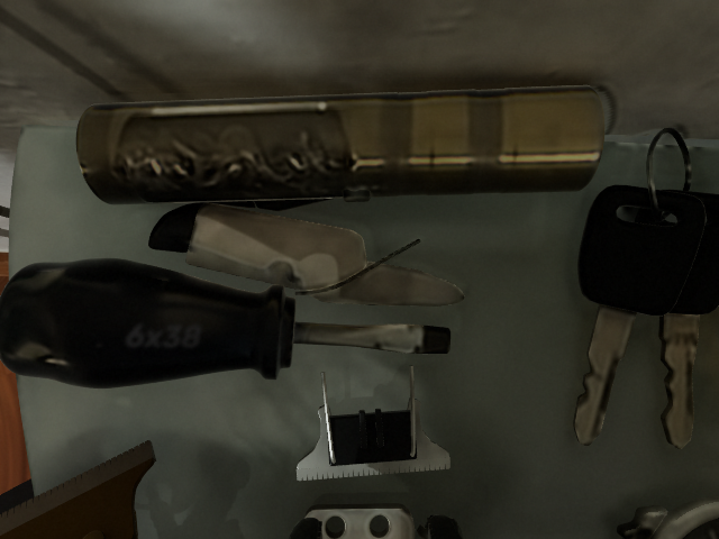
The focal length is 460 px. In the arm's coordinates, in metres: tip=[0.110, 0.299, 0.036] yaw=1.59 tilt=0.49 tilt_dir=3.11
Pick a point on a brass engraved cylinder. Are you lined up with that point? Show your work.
Brass engraved cylinder: at (149, 135)
Spot straight below the gripper: (370, 491)
Error right in the picture ~ -0.044 m
Error up in the picture ~ 0.082 m
Picture right, in the arm's axes = (cos(yaw), sin(yaw)) = (cos(1.59), sin(1.59)) = (-0.019, 1.000)
Picture up, in the arm's axes = (-sin(yaw), cos(yaw)) = (-1.000, -0.019)
Move = error right * picture right + error up * picture up = -0.044 * (-0.019, 1.000) + 0.082 * (-1.000, -0.019) = (-0.081, -0.046) m
New position = tip + move = (0.110, 0.299) + (-0.081, -0.046) = (0.029, 0.253) m
Distance to move = sqrt((-0.081)**2 + (-0.046)**2) = 0.093 m
Lined up (within 0.02 m)? 0.093 >= 0.02, so no
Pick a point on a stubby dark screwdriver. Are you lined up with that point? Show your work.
Stubby dark screwdriver: at (156, 322)
Spot straight below the gripper: (370, 491)
Error right in the picture ~ -0.042 m
Error up in the picture ~ 0.043 m
Picture right, in the arm's axes = (cos(yaw), sin(yaw)) = (cos(1.59), sin(1.59)) = (-0.019, 1.000)
Picture up, in the arm's axes = (-sin(yaw), cos(yaw)) = (-1.000, -0.019)
Move = error right * picture right + error up * picture up = -0.042 * (-0.019, 1.000) + 0.043 * (-1.000, -0.019) = (-0.042, -0.043) m
New position = tip + move = (0.110, 0.299) + (-0.042, -0.043) = (0.068, 0.256) m
Distance to move = sqrt((-0.042)**2 + (-0.043)**2) = 0.060 m
Lined up (within 0.02 m)? 0.060 >= 0.02, so no
